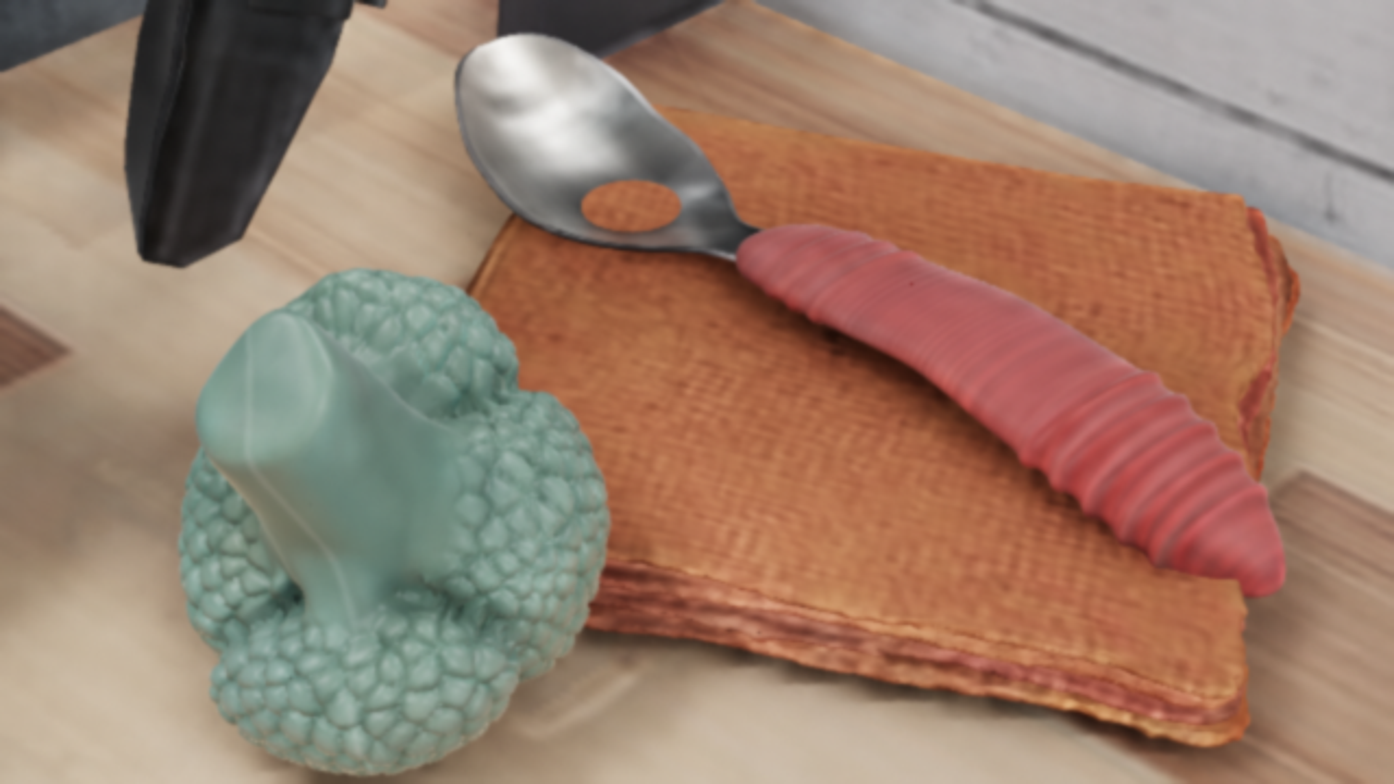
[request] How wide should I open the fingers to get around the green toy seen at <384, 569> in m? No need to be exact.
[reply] I'd say 0.05 m.
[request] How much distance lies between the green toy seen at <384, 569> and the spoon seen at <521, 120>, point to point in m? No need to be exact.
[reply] 0.11 m or so.
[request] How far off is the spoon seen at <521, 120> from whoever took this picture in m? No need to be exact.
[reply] That's 0.40 m.
